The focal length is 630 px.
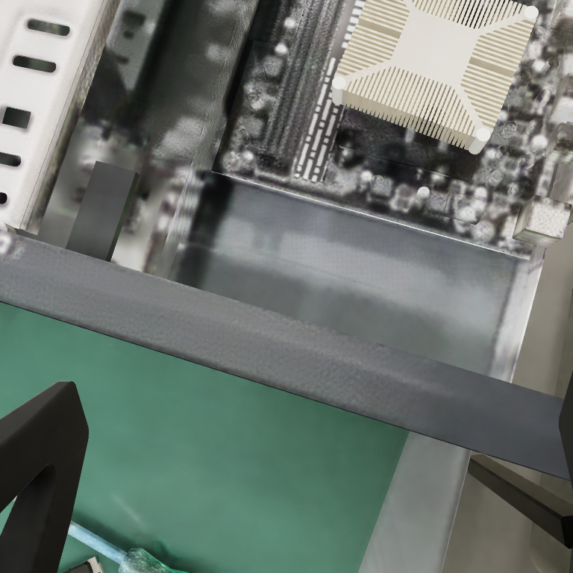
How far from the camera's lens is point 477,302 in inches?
13.21

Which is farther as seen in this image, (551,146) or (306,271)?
(306,271)

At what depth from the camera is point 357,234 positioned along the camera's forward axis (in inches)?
13.57

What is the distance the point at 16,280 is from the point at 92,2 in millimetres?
87

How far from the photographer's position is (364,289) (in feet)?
1.117

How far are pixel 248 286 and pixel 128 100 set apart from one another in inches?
4.67

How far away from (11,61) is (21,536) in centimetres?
14.4

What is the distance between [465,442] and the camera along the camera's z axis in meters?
0.159

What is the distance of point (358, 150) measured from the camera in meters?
0.321

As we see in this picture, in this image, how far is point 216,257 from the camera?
349mm

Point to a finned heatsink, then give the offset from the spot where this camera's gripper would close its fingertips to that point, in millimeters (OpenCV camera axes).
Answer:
(404,74), offset (49, -119, 177)

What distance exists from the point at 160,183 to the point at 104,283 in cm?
17.0

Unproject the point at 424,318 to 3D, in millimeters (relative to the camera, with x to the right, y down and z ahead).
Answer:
(73, 17, 336)

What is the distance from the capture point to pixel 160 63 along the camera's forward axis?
1.116 ft

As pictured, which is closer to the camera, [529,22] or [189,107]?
[529,22]

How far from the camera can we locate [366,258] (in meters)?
0.343

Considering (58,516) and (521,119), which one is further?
(521,119)

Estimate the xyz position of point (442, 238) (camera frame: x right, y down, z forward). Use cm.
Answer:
(8.4, -2.6, 34.1)
